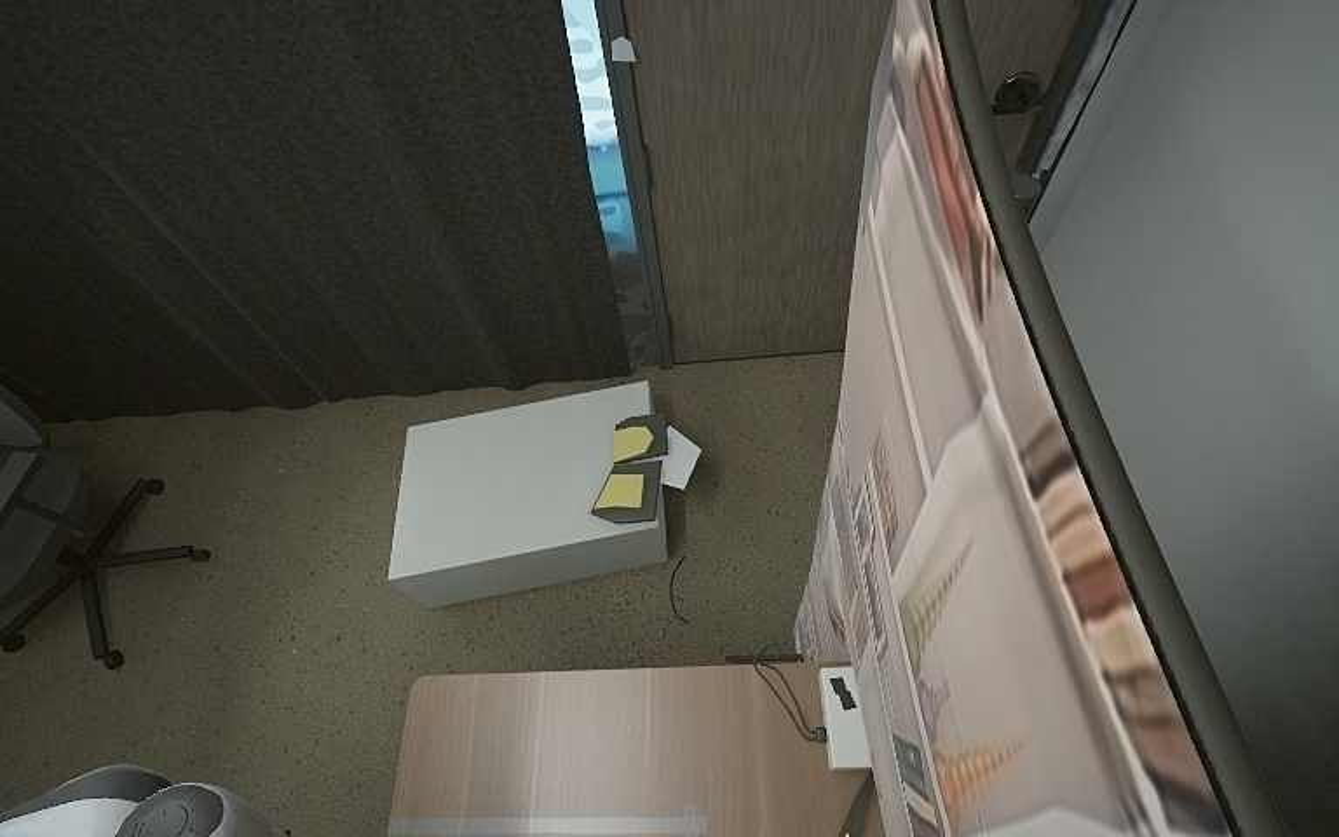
What's the actual width of the white rectangular box seen at (x=555, y=518)? A rough figure will do. Reply in plain English.
Around 0.5 m across.

In this picture, how far from the camera is the white power outlet box seen at (x=839, y=734)? A rough figure will do. Reply in plain English.
It's 1.0 m away.

In the real world, how long is the white rectangular box seen at (x=555, y=518)? A rough figure will do. Reply in plain English.
Best guess, 0.9 m.

What distance is there between the white power outlet box seen at (x=839, y=734) and the white rectangular box seen at (x=555, y=518)? A rough figure will do. Reply in plain English.
About 1.1 m, straight-line.

